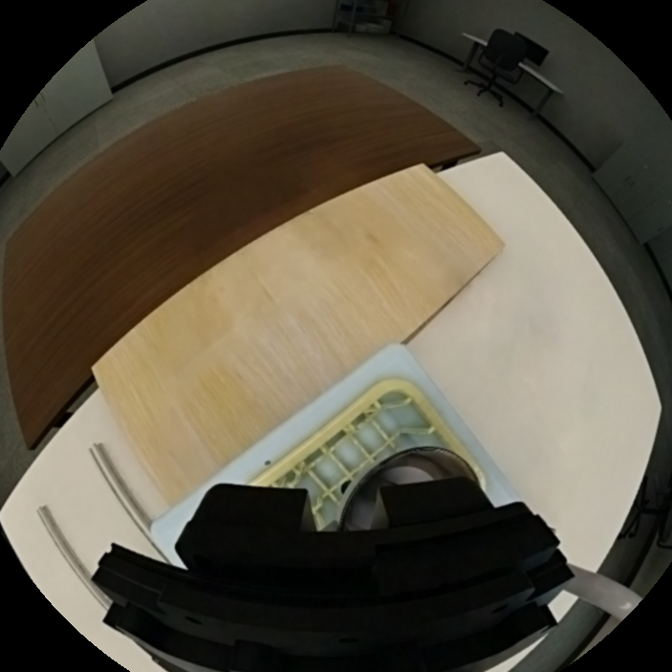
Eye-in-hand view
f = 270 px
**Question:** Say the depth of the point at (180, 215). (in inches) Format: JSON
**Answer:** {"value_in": 14.3}

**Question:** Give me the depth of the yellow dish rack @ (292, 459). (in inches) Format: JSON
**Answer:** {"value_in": 6.9}

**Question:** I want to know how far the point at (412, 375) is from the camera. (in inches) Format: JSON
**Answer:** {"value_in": 8.3}

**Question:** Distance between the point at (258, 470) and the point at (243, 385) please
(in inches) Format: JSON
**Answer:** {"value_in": 4.7}

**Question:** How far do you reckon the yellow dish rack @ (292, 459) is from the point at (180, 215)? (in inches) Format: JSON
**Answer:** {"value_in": 16.0}

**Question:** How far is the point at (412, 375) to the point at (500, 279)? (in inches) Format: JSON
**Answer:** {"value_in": 11.5}

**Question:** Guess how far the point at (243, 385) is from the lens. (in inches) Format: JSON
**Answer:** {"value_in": 11.0}

